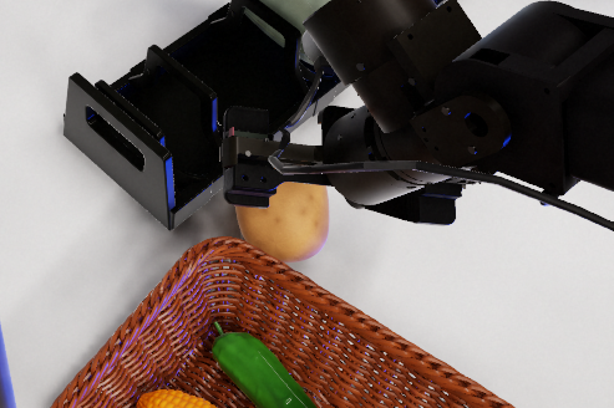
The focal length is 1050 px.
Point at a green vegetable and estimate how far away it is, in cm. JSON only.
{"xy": [257, 366], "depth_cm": 65.5}
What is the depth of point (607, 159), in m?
0.445
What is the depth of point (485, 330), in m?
0.730
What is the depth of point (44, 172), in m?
0.787
